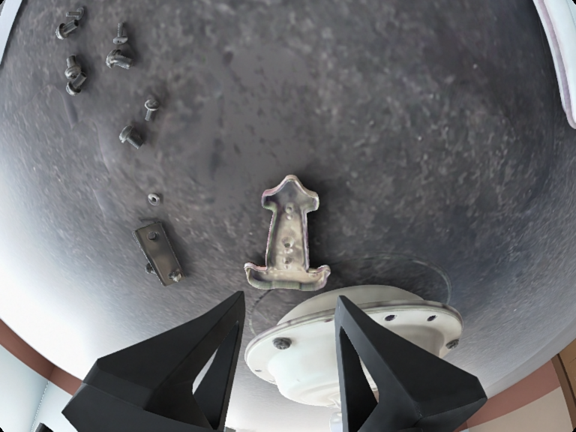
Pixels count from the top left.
Question: What's the approach-axis offset to the flat metal plate near <159, 247> from the fingertips? Use inches. No need to be exact.
Answer: 2 inches

Question: For alignment with the small silver screw near <123, 62>, what lateral step should the arm take? Use inches. No need to be exact.
Answer: Left: 3 inches

Question: I need to line up with the flat metal plate near <159, 247>. How far sideways? Use inches. No need to be exact.
Answer: Left: 4 inches

